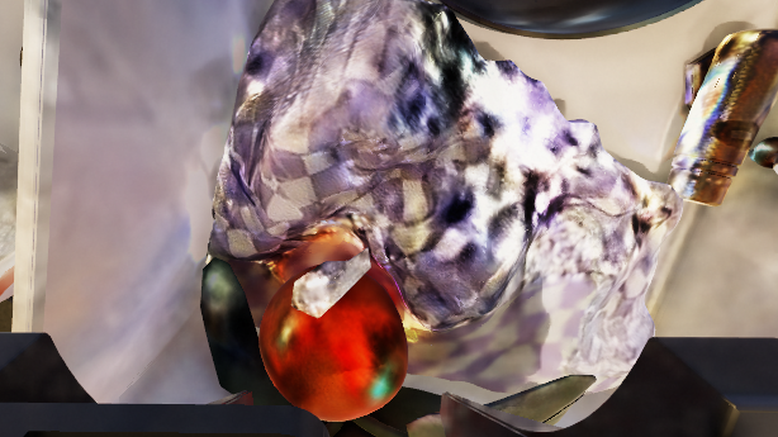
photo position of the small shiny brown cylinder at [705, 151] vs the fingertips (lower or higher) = Higher
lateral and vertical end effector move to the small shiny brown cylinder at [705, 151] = 188 mm to the right, 83 mm up
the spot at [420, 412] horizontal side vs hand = Right
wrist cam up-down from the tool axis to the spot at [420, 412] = 43 mm down
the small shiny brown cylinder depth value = 187 mm
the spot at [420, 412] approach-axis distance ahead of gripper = 30 mm
